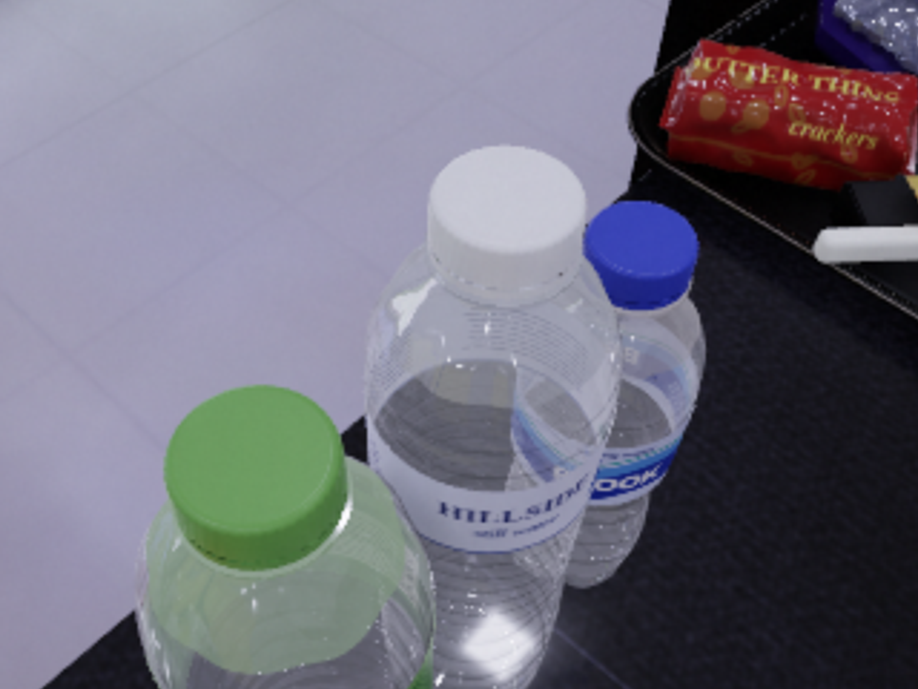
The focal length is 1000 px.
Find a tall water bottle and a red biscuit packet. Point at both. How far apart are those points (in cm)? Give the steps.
Tall water bottle: pixel (285, 650), depth: about 17.9 cm
Red biscuit packet: pixel (767, 119), depth: about 49.9 cm
Gap in the image plane: about 28.0 cm
Depth gap = 49.9 - 17.9 = 32.0 cm
Straight-line distance = sqrt(gap in the image plane^2 + depth gap^2) = sqrt(28.0^2 + 32.0^2) = 42.5 cm
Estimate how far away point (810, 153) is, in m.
0.50
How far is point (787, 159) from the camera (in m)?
0.51
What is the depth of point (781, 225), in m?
0.51
